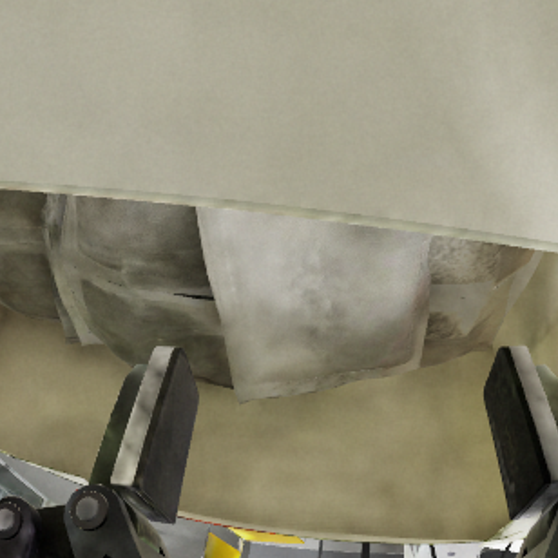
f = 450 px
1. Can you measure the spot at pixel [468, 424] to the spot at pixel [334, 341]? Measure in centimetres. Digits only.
8.7
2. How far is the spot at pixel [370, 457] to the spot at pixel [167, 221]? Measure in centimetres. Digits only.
11.4
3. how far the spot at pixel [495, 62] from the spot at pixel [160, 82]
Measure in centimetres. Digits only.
3.5
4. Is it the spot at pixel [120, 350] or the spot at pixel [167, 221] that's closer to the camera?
spot at pixel [167, 221]
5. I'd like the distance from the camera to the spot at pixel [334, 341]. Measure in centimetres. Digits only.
12.8
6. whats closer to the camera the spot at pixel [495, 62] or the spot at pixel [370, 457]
spot at pixel [495, 62]
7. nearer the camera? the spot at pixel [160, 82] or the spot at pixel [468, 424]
spot at pixel [160, 82]
